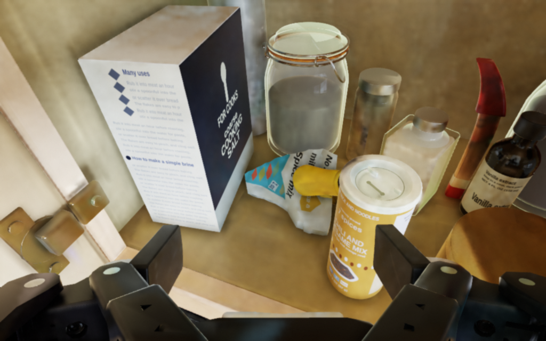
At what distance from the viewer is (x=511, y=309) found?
82 millimetres

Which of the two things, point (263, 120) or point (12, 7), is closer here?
point (12, 7)

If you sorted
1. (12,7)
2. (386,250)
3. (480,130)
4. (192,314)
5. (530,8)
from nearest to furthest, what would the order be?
(386,250) → (12,7) → (480,130) → (530,8) → (192,314)

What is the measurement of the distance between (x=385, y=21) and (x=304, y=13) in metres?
0.093

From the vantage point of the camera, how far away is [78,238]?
231 millimetres

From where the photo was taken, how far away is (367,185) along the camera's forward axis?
188 mm

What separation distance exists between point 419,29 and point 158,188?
31.6 cm

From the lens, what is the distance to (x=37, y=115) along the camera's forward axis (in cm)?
18.5

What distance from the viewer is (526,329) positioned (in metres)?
0.083

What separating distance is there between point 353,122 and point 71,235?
275 millimetres

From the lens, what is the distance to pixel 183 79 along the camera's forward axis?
0.194 m

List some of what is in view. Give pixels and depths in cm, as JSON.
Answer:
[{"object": "packet", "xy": [318, 183], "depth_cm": 29.9}, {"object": "vanilla extract bottle", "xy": [488, 185], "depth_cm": 26.5}, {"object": "salt box", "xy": [157, 104], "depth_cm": 20.9}]

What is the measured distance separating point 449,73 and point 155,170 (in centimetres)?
33.2

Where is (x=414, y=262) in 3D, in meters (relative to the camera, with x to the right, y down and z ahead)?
(0.046, 0.030, 0.100)

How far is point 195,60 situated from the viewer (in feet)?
0.679

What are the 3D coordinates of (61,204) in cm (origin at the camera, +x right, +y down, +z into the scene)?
(-14.5, 2.4, 21.1)

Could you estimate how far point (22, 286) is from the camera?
3.26 inches

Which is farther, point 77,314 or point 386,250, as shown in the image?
point 386,250
